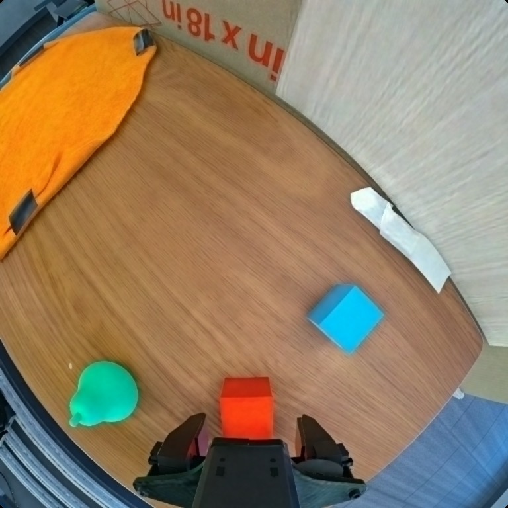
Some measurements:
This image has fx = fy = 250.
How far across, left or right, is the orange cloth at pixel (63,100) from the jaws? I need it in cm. Left 19.2 cm.
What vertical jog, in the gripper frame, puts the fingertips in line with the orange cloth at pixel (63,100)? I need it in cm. Up 26.6 cm.
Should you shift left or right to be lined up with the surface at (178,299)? Left.
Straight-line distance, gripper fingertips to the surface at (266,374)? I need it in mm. 36 mm.
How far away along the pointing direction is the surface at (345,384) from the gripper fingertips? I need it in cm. 1.8 cm.
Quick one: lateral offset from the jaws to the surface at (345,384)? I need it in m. Right 0.066 m.
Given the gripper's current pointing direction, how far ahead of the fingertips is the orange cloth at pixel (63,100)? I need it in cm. 1.1 cm.
